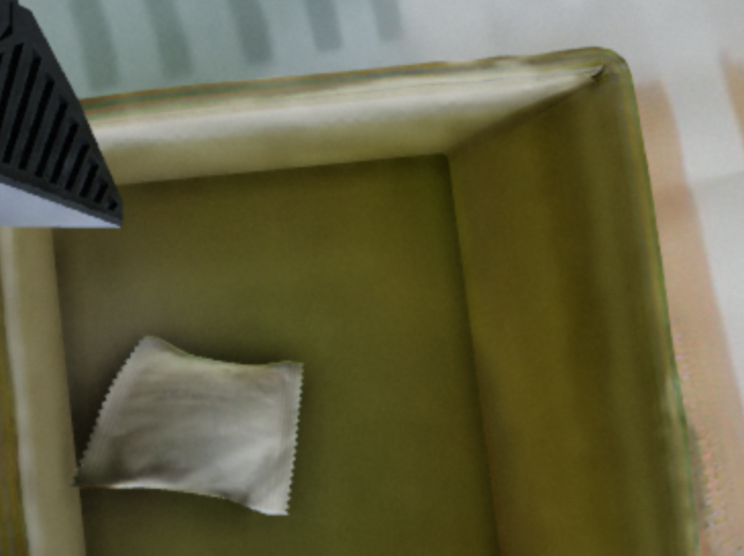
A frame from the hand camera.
1. Camera view: the spot at pixel (x=392, y=225) left or right of the gripper?
right
2. How far across, left or right, is the spot at pixel (x=382, y=5) from the jaws, in cm?
right: 2.2 cm
3. In the camera on the hand, the spot at pixel (x=392, y=225) is how much up or down from the gripper center line, in cm?
up: 5.7 cm
